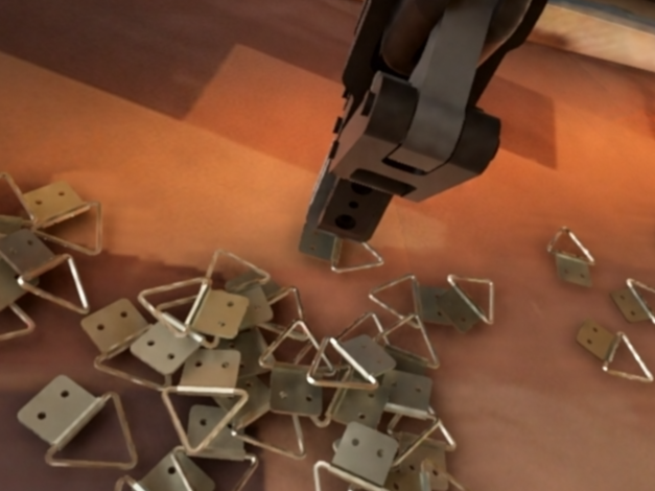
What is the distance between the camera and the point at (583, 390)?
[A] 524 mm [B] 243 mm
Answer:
B
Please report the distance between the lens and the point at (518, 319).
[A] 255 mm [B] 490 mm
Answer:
A
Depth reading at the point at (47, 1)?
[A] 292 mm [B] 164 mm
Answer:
A
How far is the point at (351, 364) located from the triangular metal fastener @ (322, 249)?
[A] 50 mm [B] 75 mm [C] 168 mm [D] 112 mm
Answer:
A
